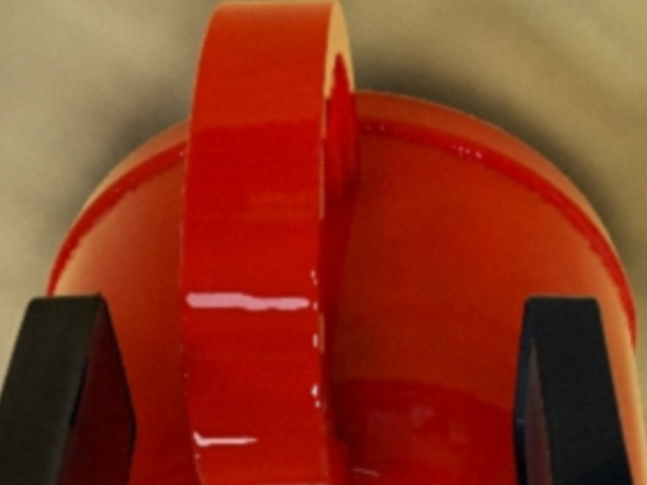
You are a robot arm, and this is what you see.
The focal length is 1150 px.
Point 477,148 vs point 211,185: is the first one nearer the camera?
no
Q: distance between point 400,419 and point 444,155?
2.1 in
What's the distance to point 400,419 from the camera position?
5.6 in
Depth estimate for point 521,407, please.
4.8 in
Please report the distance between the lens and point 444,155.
7.1 in
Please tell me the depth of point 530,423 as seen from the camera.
4.5 in
